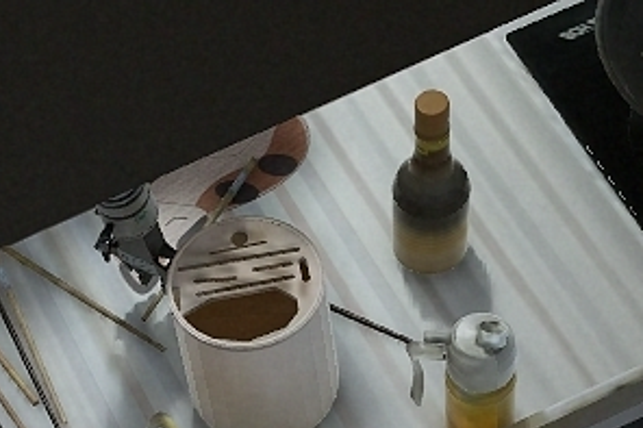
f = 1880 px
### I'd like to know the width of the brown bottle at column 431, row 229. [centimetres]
approximately 7 cm

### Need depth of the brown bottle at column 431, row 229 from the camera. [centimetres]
approximately 192 cm

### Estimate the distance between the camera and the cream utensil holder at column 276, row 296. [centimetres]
approximately 184 cm

